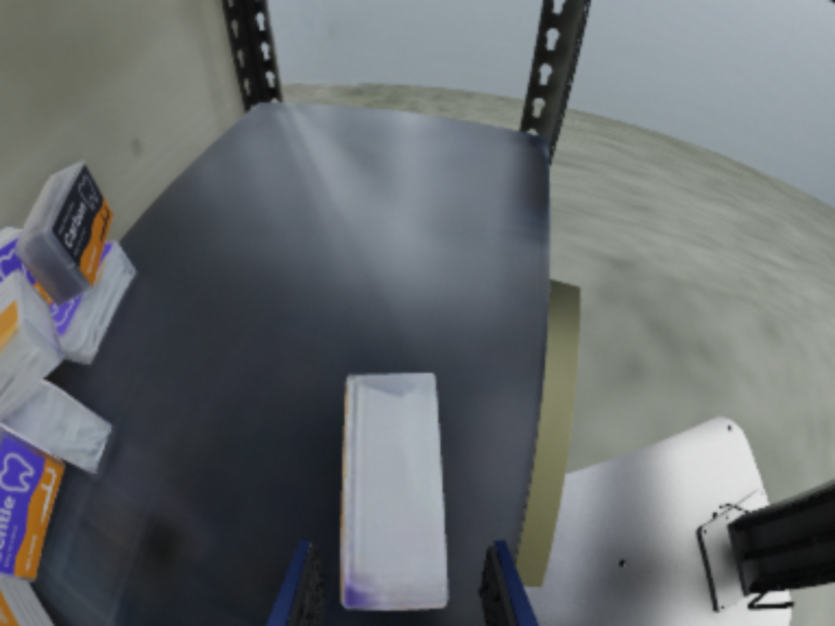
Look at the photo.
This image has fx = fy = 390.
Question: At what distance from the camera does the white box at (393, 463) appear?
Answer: 12.3 cm

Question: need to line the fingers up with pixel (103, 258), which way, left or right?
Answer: left

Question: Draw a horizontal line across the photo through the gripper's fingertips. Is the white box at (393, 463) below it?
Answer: nope

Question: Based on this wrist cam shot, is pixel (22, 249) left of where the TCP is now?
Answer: yep

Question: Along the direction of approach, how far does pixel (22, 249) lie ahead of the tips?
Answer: 6.3 cm

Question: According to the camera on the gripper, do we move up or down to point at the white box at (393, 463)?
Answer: up

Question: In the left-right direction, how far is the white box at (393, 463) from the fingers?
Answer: left: 0.3 cm

